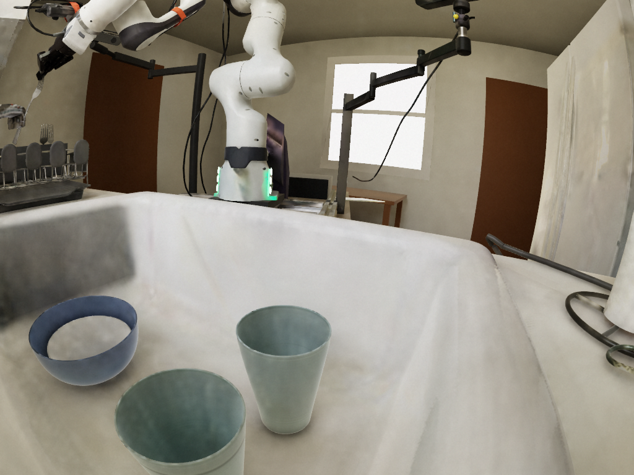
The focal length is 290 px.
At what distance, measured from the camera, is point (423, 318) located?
0.922ft

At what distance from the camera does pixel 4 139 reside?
1263 millimetres

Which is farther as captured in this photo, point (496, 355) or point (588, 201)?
point (588, 201)

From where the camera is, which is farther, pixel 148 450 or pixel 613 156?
pixel 613 156

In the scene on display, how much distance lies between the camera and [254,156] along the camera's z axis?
0.719 meters

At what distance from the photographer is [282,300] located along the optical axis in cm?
39.0

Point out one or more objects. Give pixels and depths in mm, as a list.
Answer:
- dish rack (67,188): 557 mm
- blue bowl (60,312): 320 mm
- light blue cup (181,420): 189 mm

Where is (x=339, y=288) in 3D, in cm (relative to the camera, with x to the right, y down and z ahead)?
(2.7, 6.2, 35.3)

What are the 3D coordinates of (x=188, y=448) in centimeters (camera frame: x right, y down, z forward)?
(-11.2, 18.4, 19.2)

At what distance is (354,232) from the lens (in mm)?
339

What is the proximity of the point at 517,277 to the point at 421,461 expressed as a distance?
0.245 metres

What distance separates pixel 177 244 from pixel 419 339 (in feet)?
1.329

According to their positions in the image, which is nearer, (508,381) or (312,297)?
(508,381)

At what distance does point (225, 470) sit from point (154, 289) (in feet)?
1.501

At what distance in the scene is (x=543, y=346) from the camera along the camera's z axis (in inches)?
5.23

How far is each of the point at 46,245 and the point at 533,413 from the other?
56.1 cm

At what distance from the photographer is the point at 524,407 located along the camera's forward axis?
71 mm

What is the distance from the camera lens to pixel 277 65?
635 mm
